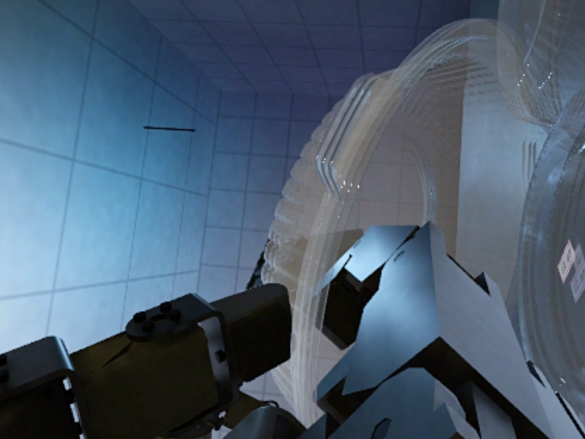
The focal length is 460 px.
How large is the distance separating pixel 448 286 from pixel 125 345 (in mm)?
101

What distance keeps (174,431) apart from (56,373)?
4.3cm

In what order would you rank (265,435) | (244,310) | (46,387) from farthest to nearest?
(244,310) → (46,387) → (265,435)

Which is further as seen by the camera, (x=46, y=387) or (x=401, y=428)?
(x=46, y=387)

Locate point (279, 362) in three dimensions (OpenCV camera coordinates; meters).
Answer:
(-0.003, 0.050, 0.166)

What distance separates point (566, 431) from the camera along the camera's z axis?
0.09m

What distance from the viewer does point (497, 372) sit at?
0.234ft

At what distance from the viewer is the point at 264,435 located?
0.08m

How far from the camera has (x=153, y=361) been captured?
14.2cm

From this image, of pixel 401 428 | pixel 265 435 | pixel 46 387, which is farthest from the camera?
pixel 46 387

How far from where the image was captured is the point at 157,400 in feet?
0.48

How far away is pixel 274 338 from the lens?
163 mm

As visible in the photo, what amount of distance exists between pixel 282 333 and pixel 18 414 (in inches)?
2.99

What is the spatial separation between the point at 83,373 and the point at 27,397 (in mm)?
14

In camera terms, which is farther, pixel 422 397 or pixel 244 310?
pixel 244 310

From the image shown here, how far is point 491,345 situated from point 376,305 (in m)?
0.03

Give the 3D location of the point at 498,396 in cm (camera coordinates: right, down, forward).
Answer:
(3.1, 2.6, 6.7)

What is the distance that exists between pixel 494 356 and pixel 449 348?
0.049 feet

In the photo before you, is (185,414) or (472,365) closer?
(472,365)

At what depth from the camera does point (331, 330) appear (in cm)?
16.8

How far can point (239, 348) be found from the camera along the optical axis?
6.12 inches

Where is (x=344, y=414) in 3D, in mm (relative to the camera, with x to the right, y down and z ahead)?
(20, 70, 169)

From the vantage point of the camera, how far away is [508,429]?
0.209 ft
